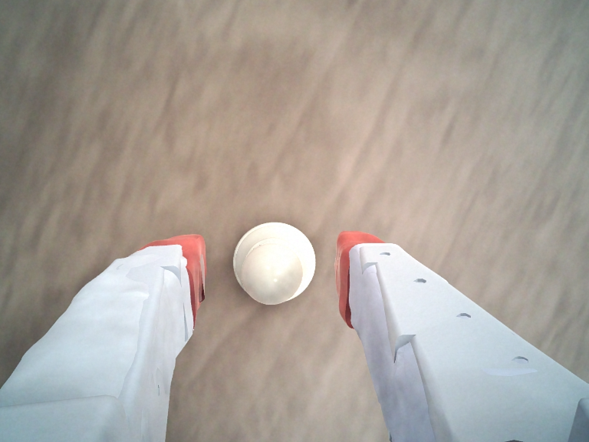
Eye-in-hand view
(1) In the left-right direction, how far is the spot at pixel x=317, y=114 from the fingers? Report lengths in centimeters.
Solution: Roughly 1.1 cm right.
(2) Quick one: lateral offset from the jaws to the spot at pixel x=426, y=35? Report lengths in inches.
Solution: 1.5 in right, more or less.
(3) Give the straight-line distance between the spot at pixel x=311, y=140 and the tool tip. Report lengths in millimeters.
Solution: Around 44 mm, I'd say.
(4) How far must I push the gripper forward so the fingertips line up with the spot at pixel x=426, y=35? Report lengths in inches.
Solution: 2.1 in in the pointing direction.
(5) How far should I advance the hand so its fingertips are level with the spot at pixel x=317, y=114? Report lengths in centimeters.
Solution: Approx. 4.4 cm.
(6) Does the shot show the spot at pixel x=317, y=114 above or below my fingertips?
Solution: In the shot, the spot at pixel x=317, y=114 is above the fingertips.
